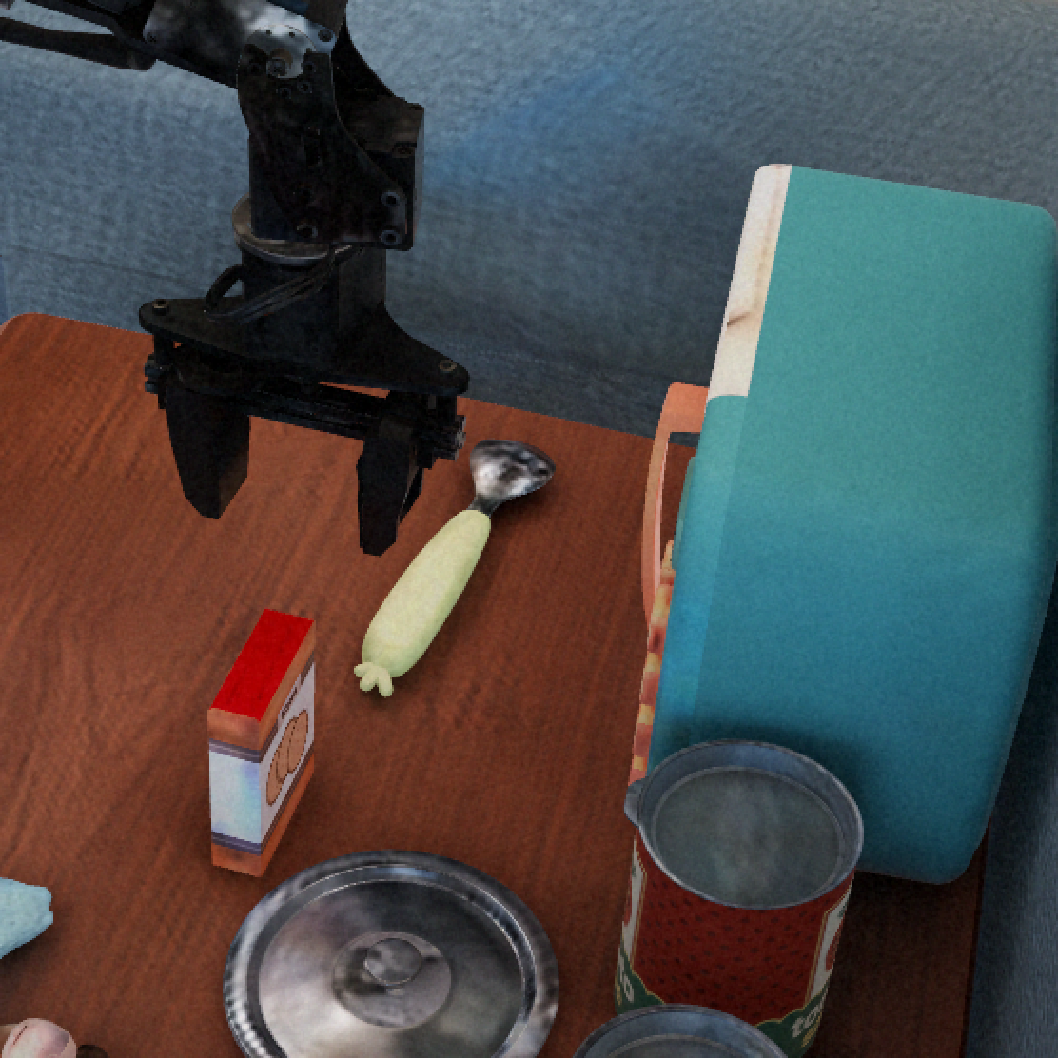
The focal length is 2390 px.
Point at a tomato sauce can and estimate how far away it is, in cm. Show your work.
Location: (720, 939)
Edge pixels: (632, 864), (844, 916)
Size in the image = sqrt((844 - 632)^2 + (916 - 864)^2) = 218 px
Actual size ≈ 6.2 cm
Depth = focal length * actual size / size in the image = 2390 * 6.2 / 218 = 68.0 cm
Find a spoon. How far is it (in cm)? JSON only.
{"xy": [415, 609], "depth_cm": 83.2}
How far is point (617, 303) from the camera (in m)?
1.00
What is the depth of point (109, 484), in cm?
89.2
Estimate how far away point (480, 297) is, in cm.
101.3
